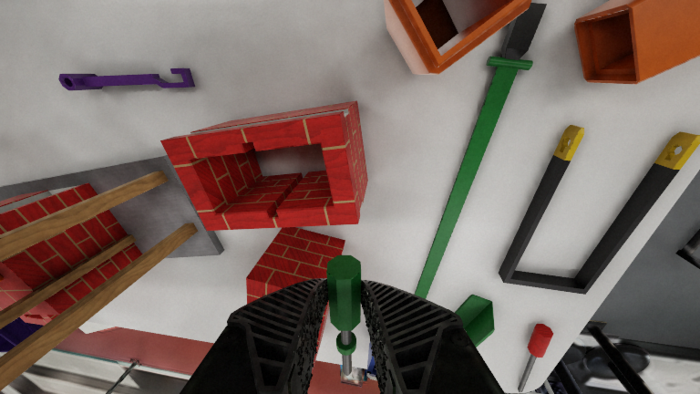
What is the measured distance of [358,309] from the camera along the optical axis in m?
0.118

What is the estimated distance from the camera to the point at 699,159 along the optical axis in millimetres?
174

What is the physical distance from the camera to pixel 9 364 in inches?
5.55

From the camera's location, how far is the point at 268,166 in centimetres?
23.4

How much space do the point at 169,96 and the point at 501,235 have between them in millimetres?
345

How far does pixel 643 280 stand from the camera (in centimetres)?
110.2

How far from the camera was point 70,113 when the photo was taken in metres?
0.242

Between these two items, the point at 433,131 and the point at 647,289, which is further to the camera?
the point at 647,289

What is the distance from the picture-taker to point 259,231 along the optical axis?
27.6 cm

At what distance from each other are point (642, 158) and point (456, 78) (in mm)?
157

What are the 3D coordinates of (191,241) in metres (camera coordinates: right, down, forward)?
(-0.196, 0.055, 0.287)

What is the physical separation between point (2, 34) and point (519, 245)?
1.697ft

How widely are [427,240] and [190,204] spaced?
0.861 ft

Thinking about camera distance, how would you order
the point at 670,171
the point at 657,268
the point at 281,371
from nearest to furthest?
the point at 281,371
the point at 670,171
the point at 657,268

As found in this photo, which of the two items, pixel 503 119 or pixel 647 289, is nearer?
pixel 503 119

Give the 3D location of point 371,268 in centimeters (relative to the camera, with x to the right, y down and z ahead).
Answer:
(2.5, 8.5, 27.6)

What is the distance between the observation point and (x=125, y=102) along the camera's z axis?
226mm

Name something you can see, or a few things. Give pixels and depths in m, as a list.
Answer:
- chimney flue liner (416, 48): 0.097 m
- purple hooked bar (73, 80): 0.198 m
- black u-shaped bracket (609, 247): 0.206 m
- green-handled rod (340, 311): 0.113 m
- long green bar (478, 145): 0.188 m
